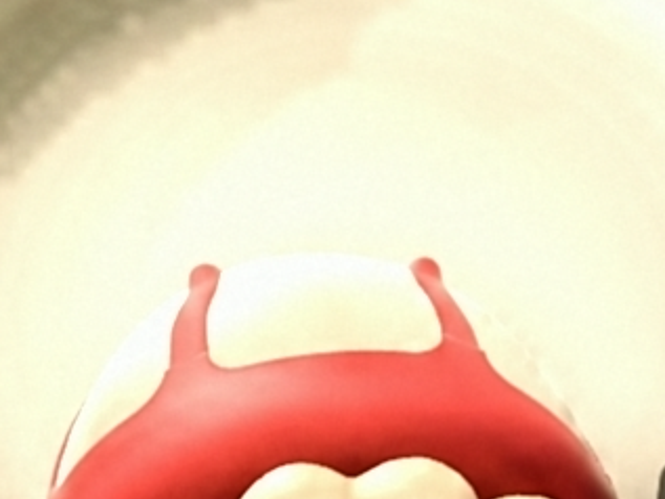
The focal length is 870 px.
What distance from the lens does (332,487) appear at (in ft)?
0.23

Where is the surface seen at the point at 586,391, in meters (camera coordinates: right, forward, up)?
(0.044, 0.151, -0.025)

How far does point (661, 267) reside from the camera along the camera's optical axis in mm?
162

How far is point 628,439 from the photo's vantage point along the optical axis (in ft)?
0.48

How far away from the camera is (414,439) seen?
79mm

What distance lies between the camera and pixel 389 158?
6.98 inches

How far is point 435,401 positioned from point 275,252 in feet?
0.29

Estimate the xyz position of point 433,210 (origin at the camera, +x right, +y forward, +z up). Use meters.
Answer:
(0.019, 0.171, 0.007)

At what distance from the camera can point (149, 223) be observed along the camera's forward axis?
172 millimetres

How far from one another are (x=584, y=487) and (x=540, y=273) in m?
0.08

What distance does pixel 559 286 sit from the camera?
0.16m

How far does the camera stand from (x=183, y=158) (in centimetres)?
17.9

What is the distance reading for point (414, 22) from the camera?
19.4cm

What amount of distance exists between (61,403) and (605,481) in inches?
3.90

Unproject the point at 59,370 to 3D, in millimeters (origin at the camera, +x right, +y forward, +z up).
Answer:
(-50, 156, -22)

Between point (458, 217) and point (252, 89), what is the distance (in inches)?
2.06
